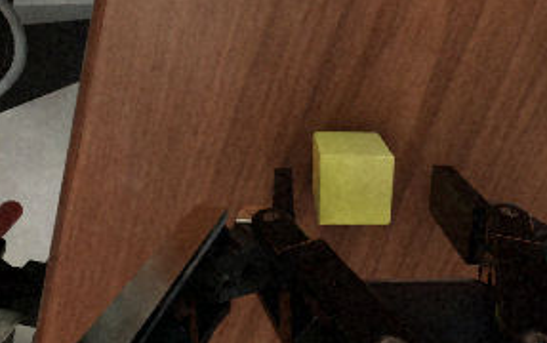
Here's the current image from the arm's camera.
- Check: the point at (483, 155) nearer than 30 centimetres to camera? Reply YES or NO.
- YES
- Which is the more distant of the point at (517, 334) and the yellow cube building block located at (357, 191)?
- The yellow cube building block located at (357, 191)
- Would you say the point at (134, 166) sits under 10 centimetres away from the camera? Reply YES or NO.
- NO
